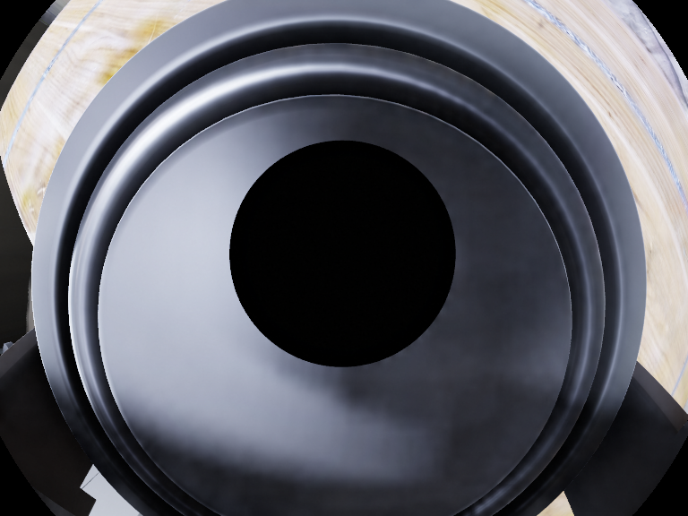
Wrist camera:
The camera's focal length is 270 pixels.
Input: How far away does the spot at [243, 214] sit from the point where this was shot (centimeters)? A rough figure will do.
Output: The spot at [243, 214] has a depth from the camera of 2 cm.
Input: How far away does the spot at [357, 364] sit from the point where this was shot (centimeters)? A rough figure will do.
Output: The spot at [357, 364] has a depth from the camera of 2 cm.
Input: How far away does the spot at [598, 106] sit from the point where this was shot (centimeters)? A rough figure will do.
Output: The spot at [598, 106] has a depth from the camera of 13 cm.
Input: how far the spot at [357, 364] from the spot at [639, 235]
I need it in centimeters. A rough figure will do.
Output: Taking depth into account, the spot at [357, 364] and the spot at [639, 235] are 3 cm apart.
Input: How far apart are the spot at [433, 359] and the spot at [598, 106] in real space, point to point (centimeters)? A rough figure will do.
Output: The actual distance between the spot at [433, 359] and the spot at [598, 106] is close to 28 cm.
Input: quick q: the spot at [550, 224] under 4.3 cm from the cam? True or false?
Output: true
